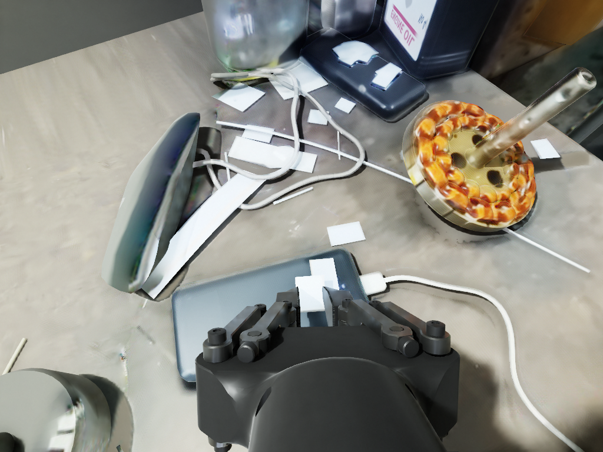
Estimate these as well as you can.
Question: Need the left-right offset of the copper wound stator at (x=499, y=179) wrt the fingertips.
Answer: 17 centimetres to the right

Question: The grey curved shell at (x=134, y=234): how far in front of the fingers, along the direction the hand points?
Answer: ~1 centimetre

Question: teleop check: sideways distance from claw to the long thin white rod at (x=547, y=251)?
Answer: 20 centimetres to the right

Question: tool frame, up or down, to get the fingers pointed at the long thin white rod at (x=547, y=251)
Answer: up

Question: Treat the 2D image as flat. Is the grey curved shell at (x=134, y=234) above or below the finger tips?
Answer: above

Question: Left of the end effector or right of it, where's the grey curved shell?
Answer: left

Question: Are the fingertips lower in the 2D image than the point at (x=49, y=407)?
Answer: no

